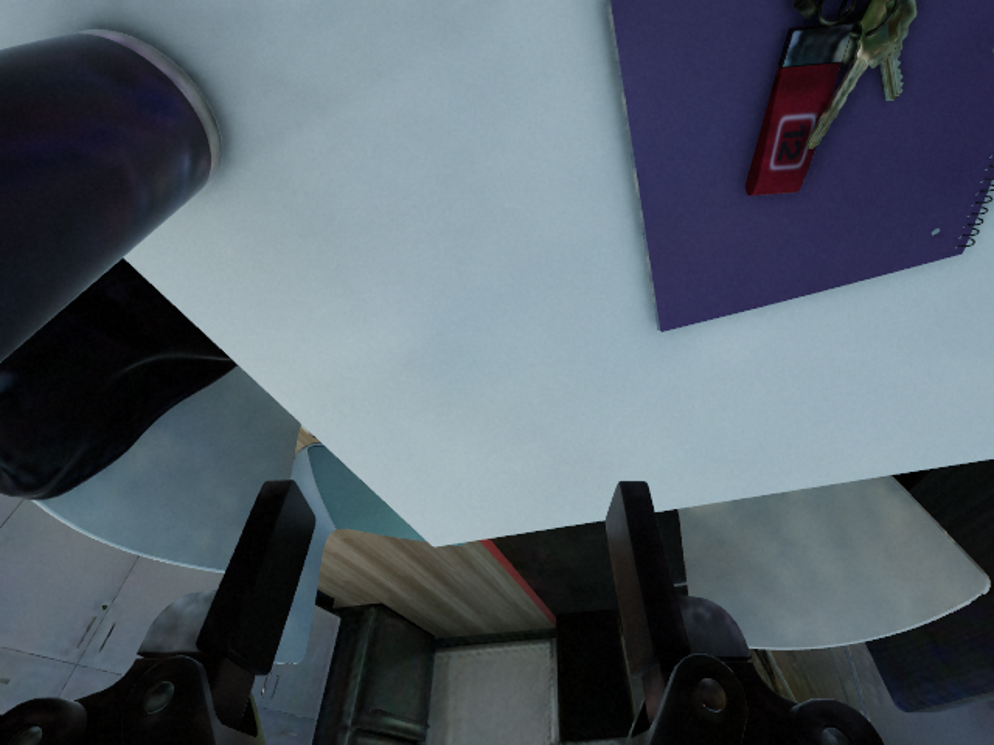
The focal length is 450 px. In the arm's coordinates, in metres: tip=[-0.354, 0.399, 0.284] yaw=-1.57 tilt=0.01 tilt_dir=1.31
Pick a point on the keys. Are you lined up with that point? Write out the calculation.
Keys: at (833, 41)
Spot straight below the gripper: (484, 163)
Offset right in the picture ≈ 0.173 m
Offset up in the picture ≈ 0.065 m
Picture right, in the arm's axes = (cos(yaw), sin(yaw)) = (cos(-1.57), sin(-1.57)) = (0.001, -1.000)
Picture up, in the arm's axes = (-sin(yaw), cos(yaw)) = (1.000, 0.001)
Move = offset right × picture right + offset up × picture up = 0.173 × (0.001, -1.000) + 0.065 × (1.000, 0.001) = (0.065, -0.173) m
Goal = tip + move = (-0.354, 0.399) + (0.065, -0.173) = (-0.289, 0.226) m
Length of the move = √(0.065² + (-0.173)²) = 0.185 m
Lined up (within 0.02 m)? 0.185 ≥ 0.02, so no
